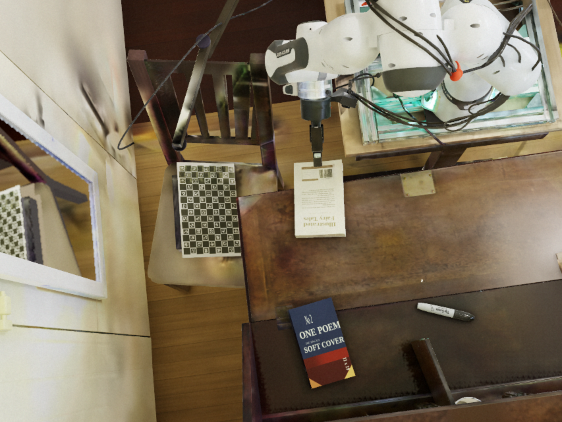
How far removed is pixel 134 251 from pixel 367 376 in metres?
1.101

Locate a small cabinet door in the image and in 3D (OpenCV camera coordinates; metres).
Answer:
[435, 381], at (0.334, 0.369, 1.448)

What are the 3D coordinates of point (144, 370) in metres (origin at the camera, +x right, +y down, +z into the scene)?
(-0.472, 0.554, 2.315)

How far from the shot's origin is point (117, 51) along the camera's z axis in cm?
255.4

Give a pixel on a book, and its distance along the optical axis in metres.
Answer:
(313, 326), 1.595 metres

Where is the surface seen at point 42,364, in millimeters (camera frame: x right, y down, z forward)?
(-523, 336, 1465)

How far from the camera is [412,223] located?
1.691 meters

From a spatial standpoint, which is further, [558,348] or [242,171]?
[242,171]

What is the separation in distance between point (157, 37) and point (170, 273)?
1.126 m

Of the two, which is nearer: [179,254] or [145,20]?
[179,254]

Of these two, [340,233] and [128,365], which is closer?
[340,233]

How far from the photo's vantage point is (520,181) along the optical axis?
1.707 m

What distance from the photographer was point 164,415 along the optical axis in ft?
7.850

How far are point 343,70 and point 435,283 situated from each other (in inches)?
25.01

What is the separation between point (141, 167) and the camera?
258.7 centimetres

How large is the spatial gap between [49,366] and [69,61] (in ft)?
2.975

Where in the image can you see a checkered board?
[214, 189]

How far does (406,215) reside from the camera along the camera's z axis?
170.0 cm

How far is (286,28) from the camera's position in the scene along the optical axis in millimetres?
2675

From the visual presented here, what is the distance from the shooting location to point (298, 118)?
8.512ft
